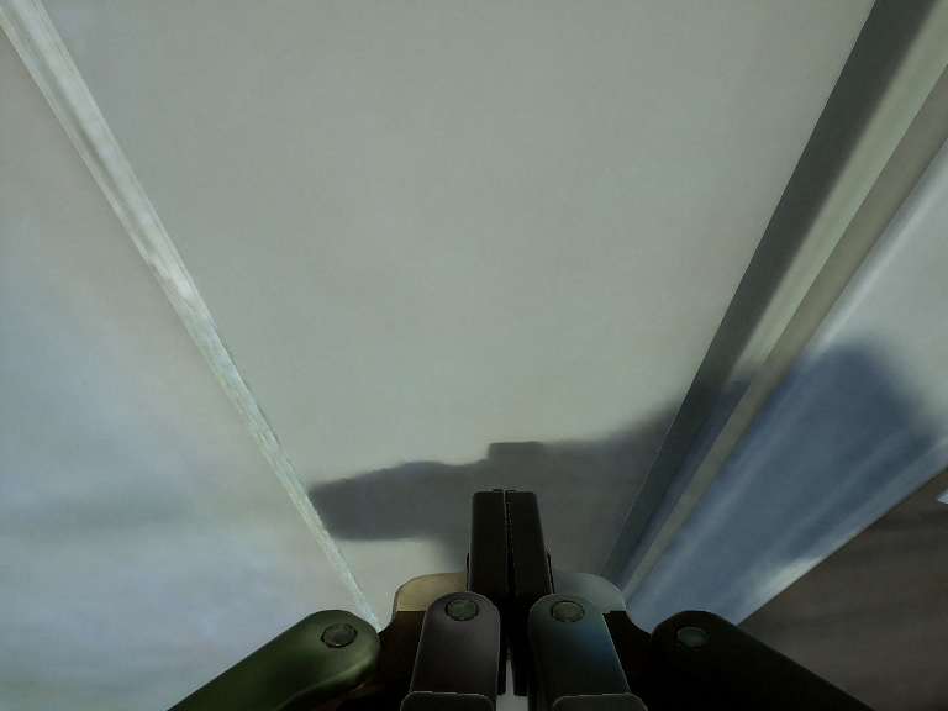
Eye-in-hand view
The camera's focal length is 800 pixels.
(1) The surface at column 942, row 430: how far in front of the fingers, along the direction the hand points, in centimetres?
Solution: Still 1.6 cm.
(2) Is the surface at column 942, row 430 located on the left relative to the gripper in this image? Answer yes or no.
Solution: no
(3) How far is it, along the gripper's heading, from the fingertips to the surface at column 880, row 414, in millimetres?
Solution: 16 mm along the approach axis.
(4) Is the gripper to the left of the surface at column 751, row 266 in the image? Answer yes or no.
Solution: yes
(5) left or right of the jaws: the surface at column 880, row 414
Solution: I'm going with right.
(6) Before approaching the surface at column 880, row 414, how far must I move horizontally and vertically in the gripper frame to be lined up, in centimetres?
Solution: You'd move 8.5 cm to the right and 2.0 cm up.
